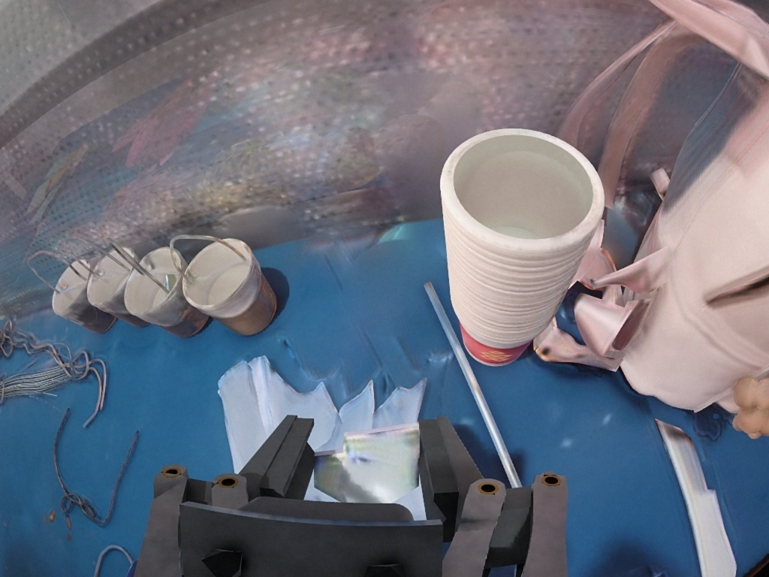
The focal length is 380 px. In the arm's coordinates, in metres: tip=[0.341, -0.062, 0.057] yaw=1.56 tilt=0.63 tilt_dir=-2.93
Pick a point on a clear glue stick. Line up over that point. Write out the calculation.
Clear glue stick: at (443, 315)
Where the gripper would land: (398, 459)
Offset right in the picture ≈ 0.039 m
Offset up in the picture ≈ 0.115 m
Picture right, in the arm's axes = (cos(yaw), sin(yaw)) = (cos(1.56), sin(1.56)) = (0.011, 1.000)
Picture up, in the arm's axes = (-sin(yaw), cos(yaw)) = (-1.000, 0.011)
Move = offset right × picture right + offset up × picture up = 0.039 × (0.011, 1.000) + 0.115 × (-1.000, 0.011) = (-0.115, 0.040) m
Goal = tip + move = (0.341, -0.062) + (-0.115, 0.040) = (0.226, -0.022) m
Distance to move = √((-0.115)² + 0.040²) = 0.122 m
Lined up to begin with (within 0.02 m)? 0.122 ≥ 0.02, so no
